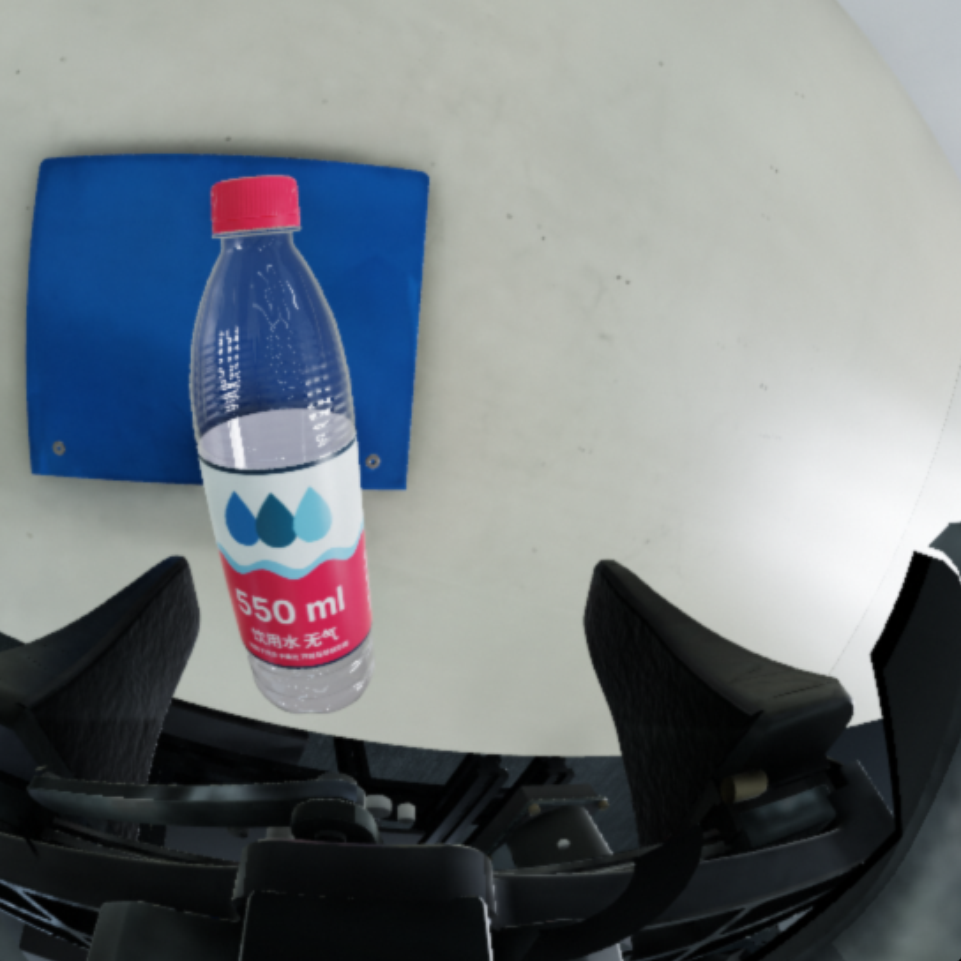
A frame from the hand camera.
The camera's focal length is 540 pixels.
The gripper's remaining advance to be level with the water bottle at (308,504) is fifty-nine millimetres.
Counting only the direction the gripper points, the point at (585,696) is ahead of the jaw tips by one hundred fifty-eight millimetres.
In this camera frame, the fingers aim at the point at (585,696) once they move down.
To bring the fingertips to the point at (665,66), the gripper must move one hundred sixty-one millimetres right, one hundred ninety-eight millimetres up and two hundred six millimetres forward.
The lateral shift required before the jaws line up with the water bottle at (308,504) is thirty-one millimetres left.
